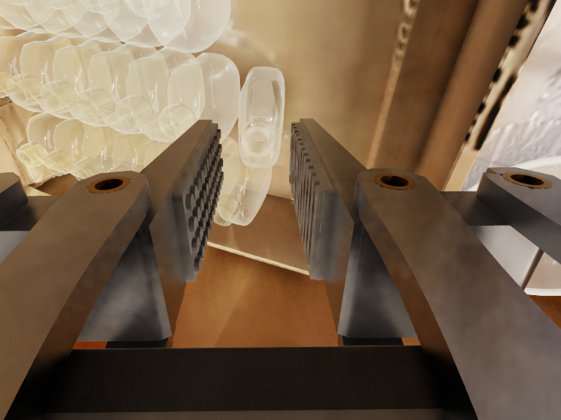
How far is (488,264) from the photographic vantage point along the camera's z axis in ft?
0.10

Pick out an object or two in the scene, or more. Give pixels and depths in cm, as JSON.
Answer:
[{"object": "clear container", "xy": [257, 113], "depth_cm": 10.7}]

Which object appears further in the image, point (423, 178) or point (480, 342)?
point (423, 178)

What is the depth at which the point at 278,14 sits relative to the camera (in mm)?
118

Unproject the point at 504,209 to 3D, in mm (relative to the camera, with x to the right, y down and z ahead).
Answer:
(32, 0, 45)

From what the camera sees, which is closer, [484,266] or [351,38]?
[484,266]

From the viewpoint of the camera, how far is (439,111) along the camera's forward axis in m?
0.12

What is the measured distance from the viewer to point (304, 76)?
13.0 centimetres

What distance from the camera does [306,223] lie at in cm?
7.1

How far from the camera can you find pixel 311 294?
144 mm

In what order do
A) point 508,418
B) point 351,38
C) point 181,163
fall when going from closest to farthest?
point 508,418
point 181,163
point 351,38

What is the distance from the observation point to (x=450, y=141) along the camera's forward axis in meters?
0.10

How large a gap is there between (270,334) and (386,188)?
102mm

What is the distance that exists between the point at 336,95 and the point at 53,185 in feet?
0.56

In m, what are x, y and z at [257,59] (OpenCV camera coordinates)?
(-0.011, -0.068, 0.132)

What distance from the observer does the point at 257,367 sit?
26mm

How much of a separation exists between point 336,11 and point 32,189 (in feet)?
0.60

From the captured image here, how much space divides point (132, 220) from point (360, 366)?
0.03 meters
